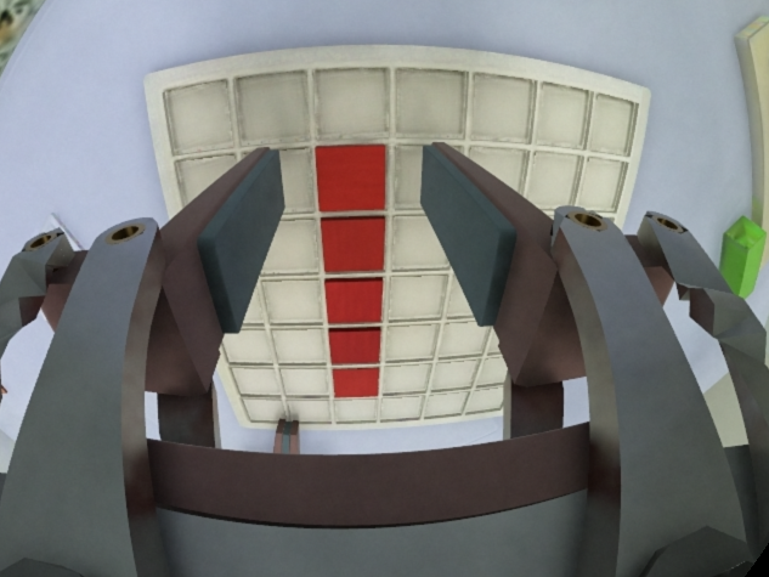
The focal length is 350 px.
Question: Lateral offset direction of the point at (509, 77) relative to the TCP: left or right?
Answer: Going by the photo, right.

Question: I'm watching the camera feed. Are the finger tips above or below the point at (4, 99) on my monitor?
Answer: In the 2D image, the finger tips are below the point at (4, 99).

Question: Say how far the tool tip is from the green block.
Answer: Approximately 0.28 m.

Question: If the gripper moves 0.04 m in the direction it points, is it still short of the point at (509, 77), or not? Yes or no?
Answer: No.

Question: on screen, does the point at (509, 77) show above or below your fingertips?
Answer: The point at (509, 77) appears above the fingertips in the photo.

